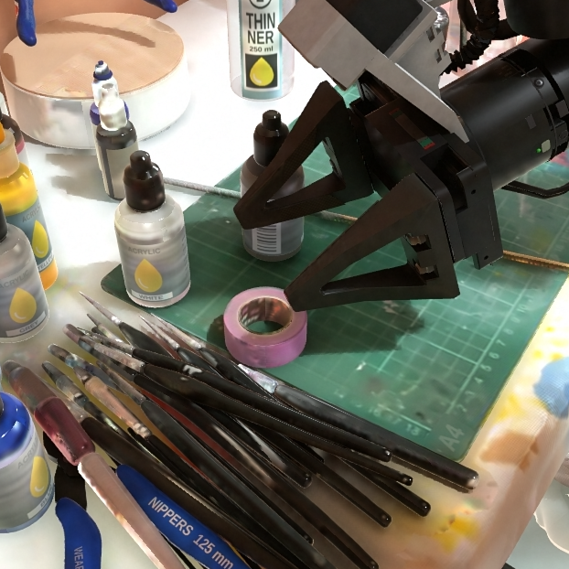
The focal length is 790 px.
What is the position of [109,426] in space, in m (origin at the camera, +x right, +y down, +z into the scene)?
(-0.082, 0.066, 0.368)

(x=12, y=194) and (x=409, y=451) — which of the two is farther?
(x=12, y=194)

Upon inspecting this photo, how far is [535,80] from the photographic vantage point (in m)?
0.36

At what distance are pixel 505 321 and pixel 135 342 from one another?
0.20 metres

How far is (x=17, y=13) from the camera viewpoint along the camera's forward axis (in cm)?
51.9

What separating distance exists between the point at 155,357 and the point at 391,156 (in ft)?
0.49

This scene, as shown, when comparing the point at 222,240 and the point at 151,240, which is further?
the point at 222,240

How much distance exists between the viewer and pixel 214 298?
436 mm

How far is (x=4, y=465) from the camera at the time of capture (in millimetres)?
303

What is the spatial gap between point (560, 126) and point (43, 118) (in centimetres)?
33.8

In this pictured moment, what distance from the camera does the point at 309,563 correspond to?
0.32 meters

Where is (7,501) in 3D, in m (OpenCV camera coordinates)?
(-0.111, 0.087, 0.317)

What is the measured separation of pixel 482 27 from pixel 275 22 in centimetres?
22.1

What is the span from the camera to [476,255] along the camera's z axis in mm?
368

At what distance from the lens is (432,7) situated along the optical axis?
1.031 feet

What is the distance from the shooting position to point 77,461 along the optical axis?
1.136 feet

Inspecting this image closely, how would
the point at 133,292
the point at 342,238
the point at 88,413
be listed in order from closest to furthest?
the point at 342,238
the point at 88,413
the point at 133,292

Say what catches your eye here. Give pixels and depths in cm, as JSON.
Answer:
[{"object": "black brush", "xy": [290, 496], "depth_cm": 33.5}, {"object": "large pink handled brush", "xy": [51, 411], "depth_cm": 35.7}, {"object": "wooden stick", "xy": [198, 187], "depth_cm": 50.6}, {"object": "pink tape roll", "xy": [279, 310], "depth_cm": 41.5}, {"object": "blue handled cutters", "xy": [222, 565], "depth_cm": 31.3}, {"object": "white paint bottle", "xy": [142, 267], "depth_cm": 40.8}]
